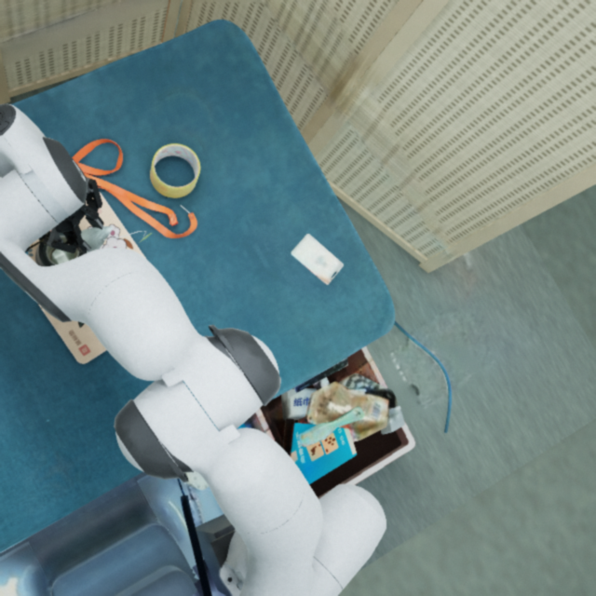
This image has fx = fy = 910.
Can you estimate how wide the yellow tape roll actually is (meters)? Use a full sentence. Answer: The yellow tape roll is roughly 0.09 meters across.
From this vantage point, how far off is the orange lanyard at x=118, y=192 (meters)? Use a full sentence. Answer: The orange lanyard at x=118, y=192 sits 1.71 meters from the camera.
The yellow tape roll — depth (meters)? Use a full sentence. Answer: The distance from the camera to the yellow tape roll is 1.71 meters.
